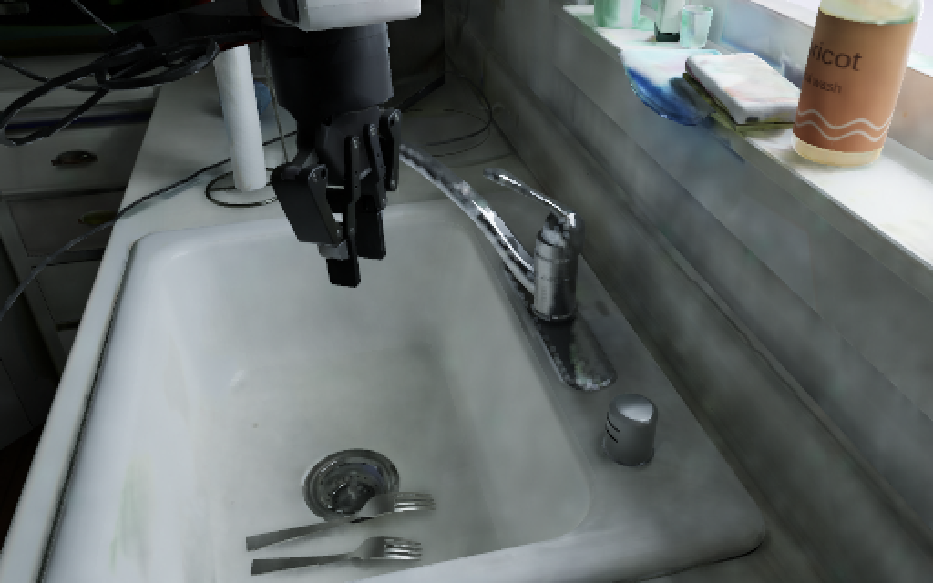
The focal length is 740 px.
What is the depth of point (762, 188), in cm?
59.6
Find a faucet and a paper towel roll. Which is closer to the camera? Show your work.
Faucet: at (553, 316), depth ≈ 79.1 cm
Paper towel roll: at (230, 64), depth ≈ 98.9 cm
Comparison: 79.1 < 98.9
Closer to the camera: faucet
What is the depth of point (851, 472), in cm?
53.1
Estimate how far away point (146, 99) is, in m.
1.553
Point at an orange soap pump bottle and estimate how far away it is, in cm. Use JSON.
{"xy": [855, 33], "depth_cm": 48.2}
